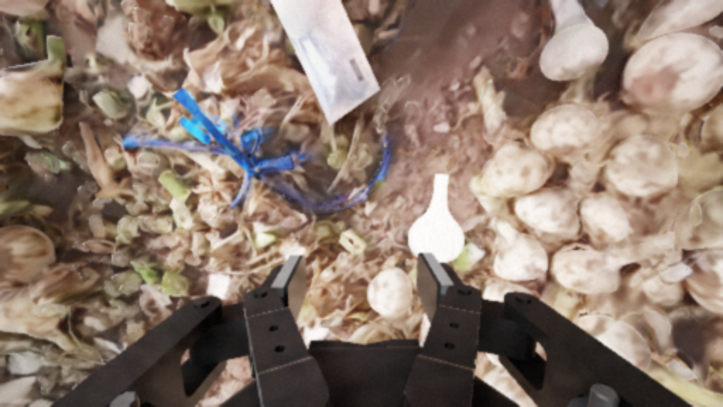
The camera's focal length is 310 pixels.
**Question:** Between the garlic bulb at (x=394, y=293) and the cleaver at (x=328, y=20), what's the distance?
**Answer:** ~22.4 cm

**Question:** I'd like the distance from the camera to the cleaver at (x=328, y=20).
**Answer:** ~23.8 cm

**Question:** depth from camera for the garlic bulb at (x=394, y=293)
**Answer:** ~25.7 cm

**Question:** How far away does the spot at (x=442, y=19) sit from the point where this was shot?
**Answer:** ~27.5 cm

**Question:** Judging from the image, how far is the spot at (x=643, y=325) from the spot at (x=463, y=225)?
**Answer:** ~16.1 cm

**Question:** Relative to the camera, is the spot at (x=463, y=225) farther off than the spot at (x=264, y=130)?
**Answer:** Yes

